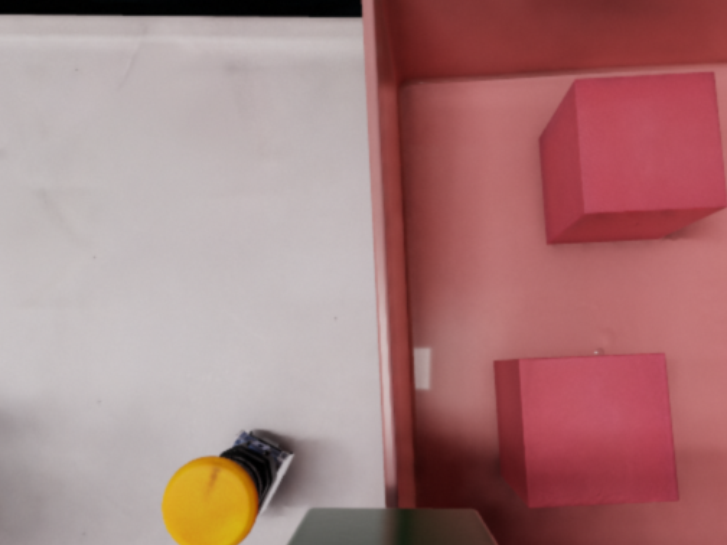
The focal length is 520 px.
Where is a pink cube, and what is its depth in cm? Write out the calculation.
Location: (610, 176)
Edge pixels: (540, 164), (722, 151)
Span in the image = sqrt((722 - 540)^2 + (164 - 151)^2) = 182 px
Real span: about 8.1 cm
Depth = focal length * real span / span in the image = 520 * 8.1 / 182 = 23.1 cm
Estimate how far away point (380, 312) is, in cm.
17.8
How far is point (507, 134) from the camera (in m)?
0.282
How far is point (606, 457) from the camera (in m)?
0.208
